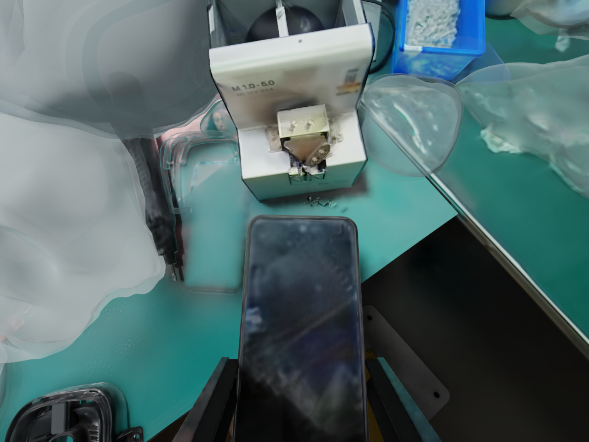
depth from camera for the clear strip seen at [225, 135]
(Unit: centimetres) It's about 29.8 cm away.
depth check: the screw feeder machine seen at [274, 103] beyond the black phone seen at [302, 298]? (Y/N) Y
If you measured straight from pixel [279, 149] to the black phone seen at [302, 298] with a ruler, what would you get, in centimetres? The distance is about 14.3 cm.
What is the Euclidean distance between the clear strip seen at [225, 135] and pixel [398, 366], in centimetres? Looks like 102.4 cm.
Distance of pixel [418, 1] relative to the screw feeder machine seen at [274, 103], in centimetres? Looks like 31.8 cm.
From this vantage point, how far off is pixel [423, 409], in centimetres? Estimated at 85.1 cm.
